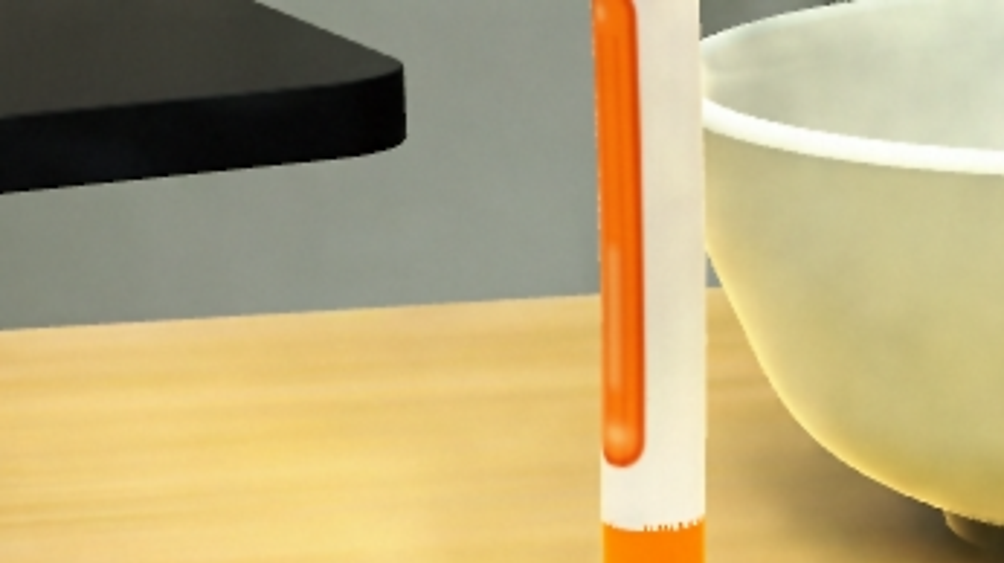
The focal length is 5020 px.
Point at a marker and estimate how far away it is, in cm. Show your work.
Position in the image: (631, 146)
Edges: (601, 266), (704, 264)
Apparent size = √((704 - 601)² + (266 - 264)²) = 103 px
Physical size ≈ 1.0 cm
Depth = focal length · physical size / apparent size = 5020 · 1.0 / 103 = 48.7 cm
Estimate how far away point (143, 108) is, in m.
0.99
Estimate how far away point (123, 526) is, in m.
0.68
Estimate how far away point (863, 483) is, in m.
0.70
